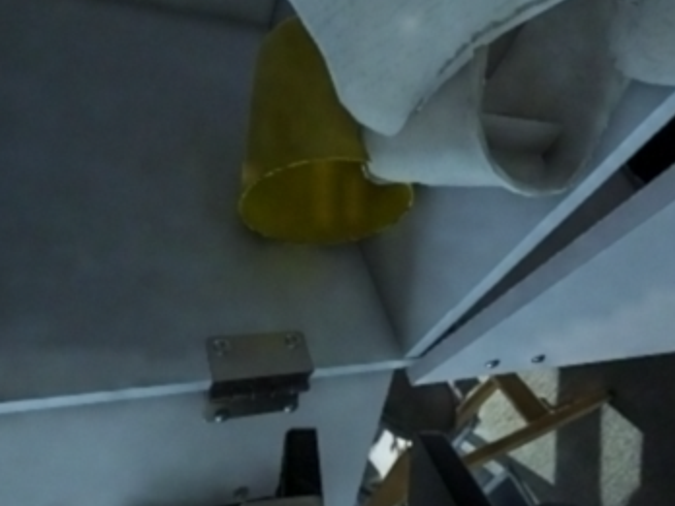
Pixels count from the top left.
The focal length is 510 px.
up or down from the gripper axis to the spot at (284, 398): down
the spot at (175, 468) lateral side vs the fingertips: left
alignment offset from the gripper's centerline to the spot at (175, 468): 70 mm to the left, 65 mm down
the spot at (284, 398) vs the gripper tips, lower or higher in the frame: higher
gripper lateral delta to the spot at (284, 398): 20 mm to the left
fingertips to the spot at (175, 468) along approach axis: 116 mm
